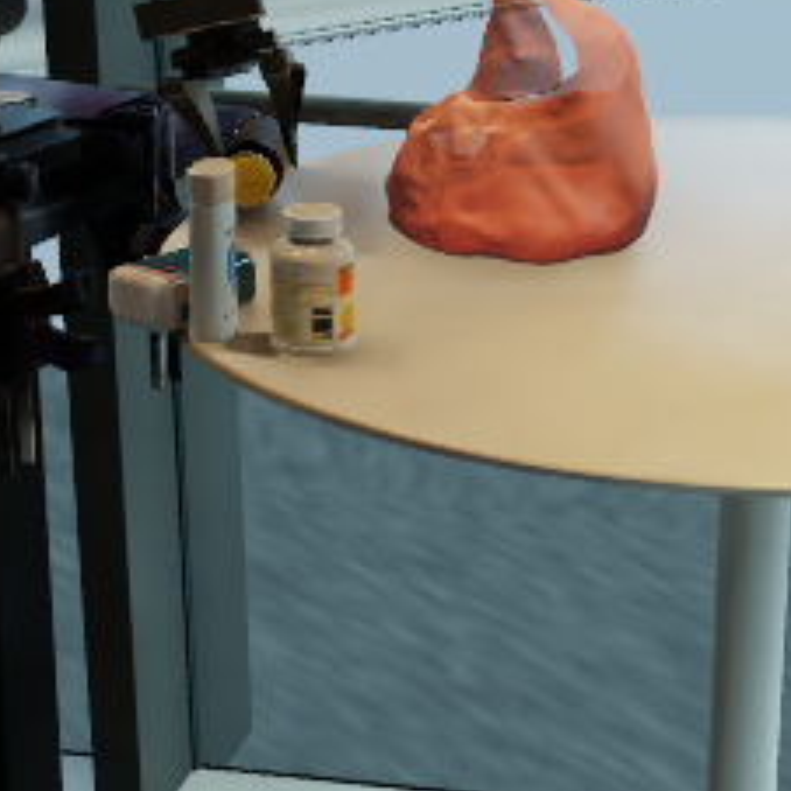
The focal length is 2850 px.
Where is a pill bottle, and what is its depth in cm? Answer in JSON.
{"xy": [299, 295], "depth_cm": 187.7}
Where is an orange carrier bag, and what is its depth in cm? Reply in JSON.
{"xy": [516, 187], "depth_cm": 206.3}
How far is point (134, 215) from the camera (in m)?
2.337
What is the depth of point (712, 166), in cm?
238.6
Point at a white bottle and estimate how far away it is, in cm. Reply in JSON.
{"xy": [208, 302], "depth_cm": 190.5}
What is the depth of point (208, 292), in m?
1.902
